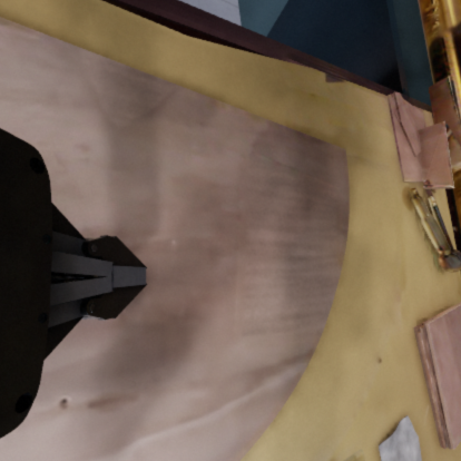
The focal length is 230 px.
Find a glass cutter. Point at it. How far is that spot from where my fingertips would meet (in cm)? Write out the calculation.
Where the fingertips would meet: pixel (126, 276), depth ≈ 16.0 cm
Glass cutter: pixel (433, 235), depth ≈ 36.6 cm
Ahead = object depth − fingertip depth = 36.6 − 16.0 = 20.6 cm
Right of the fingertips ≈ 39.8 cm
Down from the fingertips ≈ -4.2 cm
Distance = √(ahead² + right² + down²) = √(20.6² + 39.8² + (-4.2)²) = 45.0 cm
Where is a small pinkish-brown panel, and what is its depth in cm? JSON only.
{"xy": [454, 389], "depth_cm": 33.5}
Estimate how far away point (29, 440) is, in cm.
14.1
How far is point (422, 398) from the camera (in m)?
0.330
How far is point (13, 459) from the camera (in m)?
0.137
